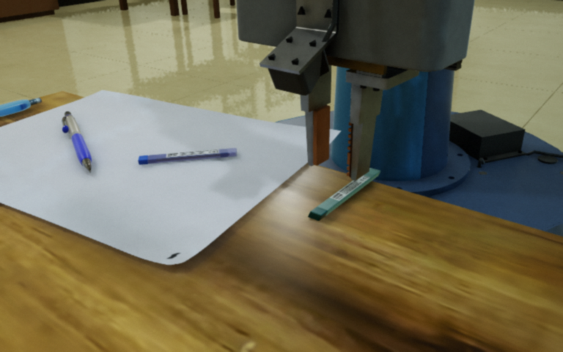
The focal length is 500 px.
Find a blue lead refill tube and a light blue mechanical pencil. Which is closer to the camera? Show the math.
Blue lead refill tube: at (221, 153), depth ≈ 38.7 cm
Light blue mechanical pencil: at (25, 105), depth ≈ 51.2 cm
Compare the depths: 38.7 < 51.2
Closer: blue lead refill tube
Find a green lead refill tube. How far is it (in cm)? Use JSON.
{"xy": [345, 192], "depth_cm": 32.7}
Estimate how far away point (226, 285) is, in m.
0.255
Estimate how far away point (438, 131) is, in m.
0.704
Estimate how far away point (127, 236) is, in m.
0.294
